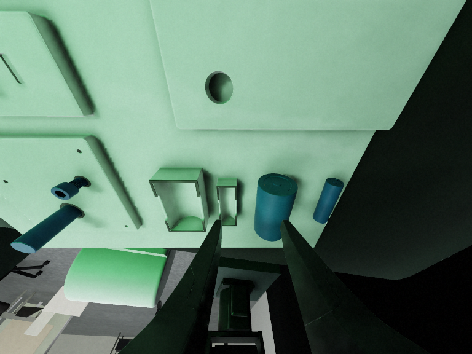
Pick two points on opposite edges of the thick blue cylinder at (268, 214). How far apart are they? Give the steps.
True size ≈ 6.5 cm
Opposite edges: (262, 238), (280, 174)
Apparent size = √((280 - 262)² + (238 - 174)²) = 66 px
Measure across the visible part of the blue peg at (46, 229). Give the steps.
True size ≈ 1.7 cm
Opposite edges: (41, 221), (52, 238)
Apparent size = √((52 - 41)² + (238 - 221)²) = 20 px
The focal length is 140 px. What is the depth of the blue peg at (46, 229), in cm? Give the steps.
Depth = focal length × true size / apparent size = 140 × 1.7 / 20 = 11.9 cm
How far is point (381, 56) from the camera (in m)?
0.079
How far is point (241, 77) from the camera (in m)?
0.083
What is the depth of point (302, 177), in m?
0.138
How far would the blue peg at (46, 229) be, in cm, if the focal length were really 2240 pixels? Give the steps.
Depth = focal length × true size / apparent size = 2240 × 1.7 / 20 = 190.4 cm
